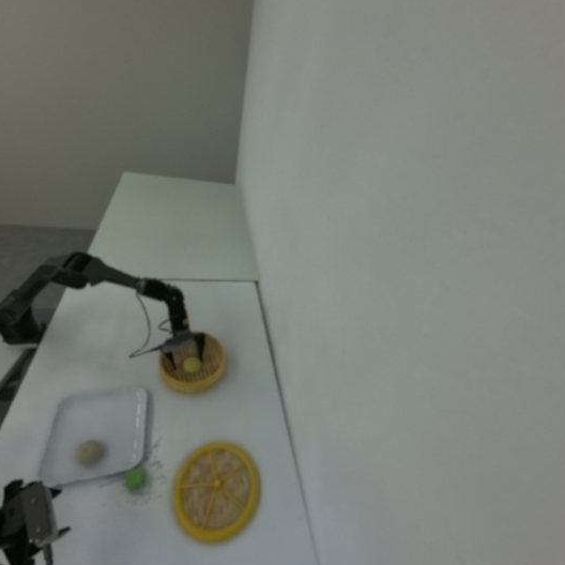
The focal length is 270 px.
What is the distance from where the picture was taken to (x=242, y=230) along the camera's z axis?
1681 mm

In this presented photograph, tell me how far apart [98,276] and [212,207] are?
123.9 cm

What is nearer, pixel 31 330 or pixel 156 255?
pixel 31 330

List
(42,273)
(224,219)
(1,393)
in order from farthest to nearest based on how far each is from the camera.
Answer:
(224,219) > (1,393) > (42,273)

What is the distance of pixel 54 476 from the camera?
561 mm

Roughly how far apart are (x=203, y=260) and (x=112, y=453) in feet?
3.013

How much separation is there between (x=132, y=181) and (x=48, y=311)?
47.54 inches

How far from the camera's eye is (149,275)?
1.180 m

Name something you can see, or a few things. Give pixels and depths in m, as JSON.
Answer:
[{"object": "beige steamed bun", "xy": [86, 448], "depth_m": 0.592}, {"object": "white plate", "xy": [72, 424], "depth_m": 0.653}, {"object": "woven steamer lid", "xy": [202, 485], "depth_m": 0.607}]

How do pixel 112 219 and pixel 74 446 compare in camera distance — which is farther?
pixel 112 219

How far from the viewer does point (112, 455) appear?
2.050 ft

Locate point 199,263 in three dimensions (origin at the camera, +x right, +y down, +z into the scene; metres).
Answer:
(-0.452, -0.093, 1.331)

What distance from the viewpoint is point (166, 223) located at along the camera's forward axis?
154.3cm

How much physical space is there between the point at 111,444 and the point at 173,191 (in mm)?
1665

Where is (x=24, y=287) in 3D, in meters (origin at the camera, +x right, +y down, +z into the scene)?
(-0.734, 0.012, 0.690)

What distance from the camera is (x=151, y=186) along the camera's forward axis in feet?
6.054

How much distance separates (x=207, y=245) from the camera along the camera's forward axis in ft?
4.816

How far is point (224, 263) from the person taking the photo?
1.380m
